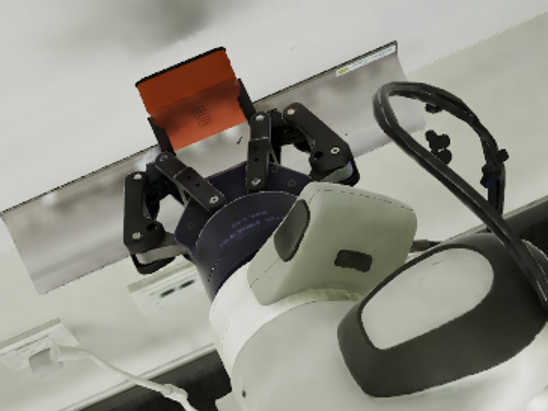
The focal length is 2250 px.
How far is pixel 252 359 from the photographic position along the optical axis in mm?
1159

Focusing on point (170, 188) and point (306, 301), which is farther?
point (170, 188)

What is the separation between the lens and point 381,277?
1.185 meters

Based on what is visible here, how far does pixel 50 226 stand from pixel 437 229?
831 millimetres

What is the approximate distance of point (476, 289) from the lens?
1.096 m

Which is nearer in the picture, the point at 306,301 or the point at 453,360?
the point at 453,360

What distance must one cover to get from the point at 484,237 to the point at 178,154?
52.9 centimetres

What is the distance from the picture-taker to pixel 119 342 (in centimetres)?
225.5

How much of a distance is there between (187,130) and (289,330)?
0.794ft

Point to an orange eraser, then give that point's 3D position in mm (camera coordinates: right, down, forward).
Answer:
(172,98), at (-58, -61, 1291)

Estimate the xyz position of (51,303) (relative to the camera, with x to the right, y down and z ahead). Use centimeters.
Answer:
(-19.8, 8.7, 200.1)

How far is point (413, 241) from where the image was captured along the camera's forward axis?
1239 millimetres

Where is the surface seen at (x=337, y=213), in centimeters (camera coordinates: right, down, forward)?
(3.3, 0.4, 115.9)

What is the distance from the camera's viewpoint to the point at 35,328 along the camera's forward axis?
2.051 meters

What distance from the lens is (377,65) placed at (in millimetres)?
1629

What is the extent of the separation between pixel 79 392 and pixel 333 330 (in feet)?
4.198

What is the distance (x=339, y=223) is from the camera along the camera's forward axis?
116.2 centimetres

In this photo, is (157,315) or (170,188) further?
(157,315)
